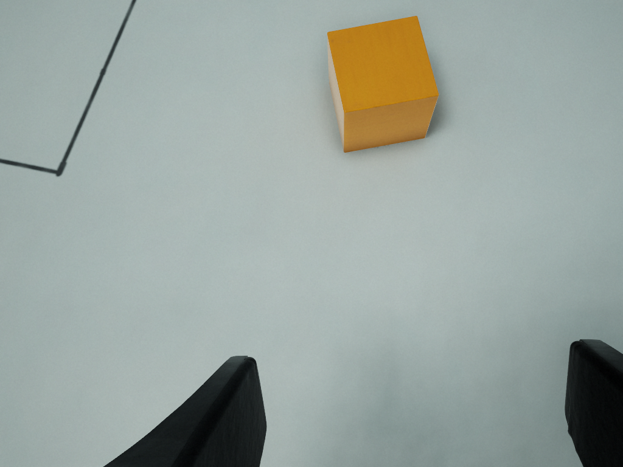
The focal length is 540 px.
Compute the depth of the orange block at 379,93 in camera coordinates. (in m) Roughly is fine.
By my estimate, the orange block at 379,93 is 0.22 metres from the camera.
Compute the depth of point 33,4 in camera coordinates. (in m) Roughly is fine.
By my estimate, point 33,4 is 0.29 metres from the camera.
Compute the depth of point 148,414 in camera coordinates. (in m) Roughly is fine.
By my estimate, point 148,414 is 0.23 metres from the camera.
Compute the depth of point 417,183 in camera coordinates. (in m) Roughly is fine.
By my estimate, point 417,183 is 0.25 metres from the camera.
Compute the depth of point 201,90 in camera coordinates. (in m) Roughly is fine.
By my estimate, point 201,90 is 0.27 metres from the camera.
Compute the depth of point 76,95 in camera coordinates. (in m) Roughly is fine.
By my estimate, point 76,95 is 0.28 metres from the camera.
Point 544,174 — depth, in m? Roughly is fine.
Point 544,174 sits 0.25 metres from the camera.
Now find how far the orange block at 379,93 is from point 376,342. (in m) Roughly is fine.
The Euclidean distance from point 376,342 to the orange block at 379,93 measures 0.10 metres.
